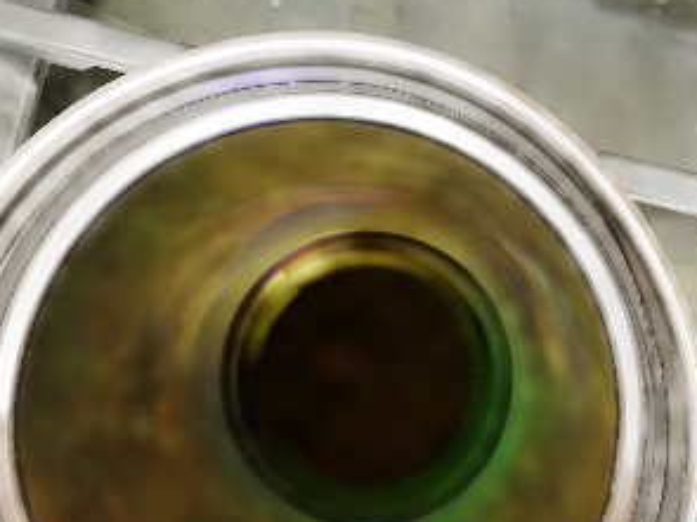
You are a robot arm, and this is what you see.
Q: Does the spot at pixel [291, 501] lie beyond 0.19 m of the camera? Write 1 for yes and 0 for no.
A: 1
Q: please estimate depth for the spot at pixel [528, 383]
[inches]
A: 9.9 in
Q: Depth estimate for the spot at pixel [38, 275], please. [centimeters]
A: 13.8 cm
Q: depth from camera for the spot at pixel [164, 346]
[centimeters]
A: 22.4 cm
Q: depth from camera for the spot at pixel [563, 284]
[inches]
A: 6.5 in
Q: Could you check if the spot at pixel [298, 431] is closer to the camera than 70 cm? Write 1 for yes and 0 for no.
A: 1
